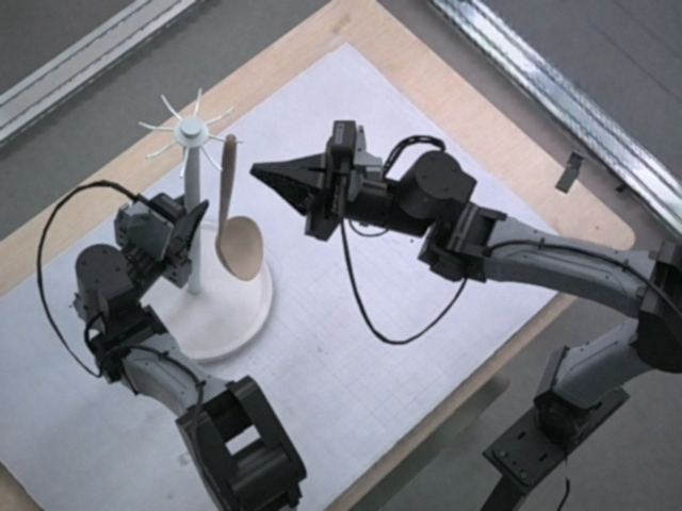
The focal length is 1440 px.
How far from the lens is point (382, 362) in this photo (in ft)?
6.427

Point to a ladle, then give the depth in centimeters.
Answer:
(239, 258), 186.2 centimeters

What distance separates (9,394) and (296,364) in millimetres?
380

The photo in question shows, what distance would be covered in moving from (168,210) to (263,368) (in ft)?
1.224

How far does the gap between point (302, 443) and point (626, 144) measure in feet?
4.159

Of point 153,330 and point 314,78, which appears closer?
point 153,330

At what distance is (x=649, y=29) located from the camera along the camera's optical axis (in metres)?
3.070

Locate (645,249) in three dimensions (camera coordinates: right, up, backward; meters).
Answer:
(0.596, 0.011, -2.825)

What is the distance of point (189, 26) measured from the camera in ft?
9.683

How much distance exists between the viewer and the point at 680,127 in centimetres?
296.4

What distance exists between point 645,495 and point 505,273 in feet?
3.750

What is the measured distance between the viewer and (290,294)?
78.38 inches

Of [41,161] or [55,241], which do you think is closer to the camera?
[55,241]

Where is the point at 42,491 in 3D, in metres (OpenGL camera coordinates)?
(-0.379, -0.299, -1.831)

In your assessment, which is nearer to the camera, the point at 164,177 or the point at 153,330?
the point at 153,330

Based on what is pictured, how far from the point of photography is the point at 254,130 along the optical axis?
210.4 cm

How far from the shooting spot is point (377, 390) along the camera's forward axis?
6.365 feet

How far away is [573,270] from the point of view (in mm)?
1557
